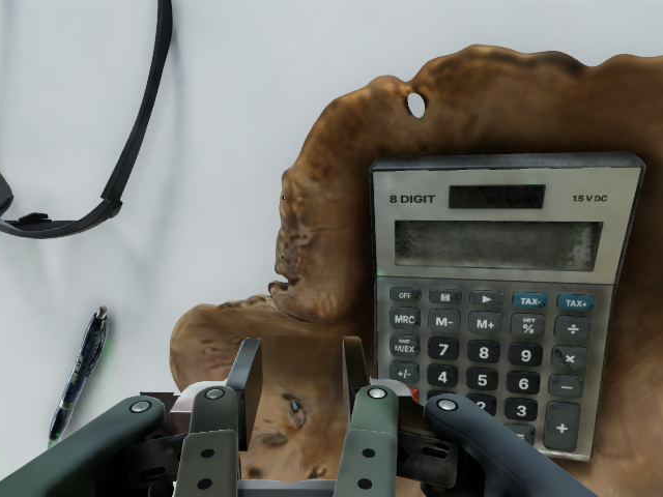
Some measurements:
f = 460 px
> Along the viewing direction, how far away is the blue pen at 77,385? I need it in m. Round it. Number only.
0.32
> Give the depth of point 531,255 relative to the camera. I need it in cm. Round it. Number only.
19
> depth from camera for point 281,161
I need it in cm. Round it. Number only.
25
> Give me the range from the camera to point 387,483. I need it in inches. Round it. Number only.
4
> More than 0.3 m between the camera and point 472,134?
No.
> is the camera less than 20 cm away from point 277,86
No.
